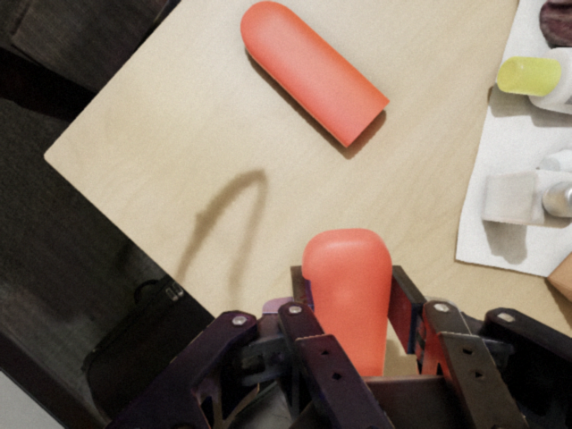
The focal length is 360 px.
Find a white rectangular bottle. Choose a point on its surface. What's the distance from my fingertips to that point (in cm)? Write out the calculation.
Where the fingertips would meet: pixel (343, 284), depth ≈ 17.1 cm
White rectangular bottle: pixel (516, 197), depth ≈ 21.4 cm
Ahead = object depth - fingertip depth = 21.4 - 17.1 = 4.3 cm
Right of the fingertips ≈ 10.8 cm
Down from the fingertips ≈ -4.2 cm
Total distance = √(ahead² + right² + down²) = √(4.3² + 10.8² + (-4.2)²) = 12.4 cm
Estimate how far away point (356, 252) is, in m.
0.143
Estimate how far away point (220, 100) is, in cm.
25.3
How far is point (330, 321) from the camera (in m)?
0.160
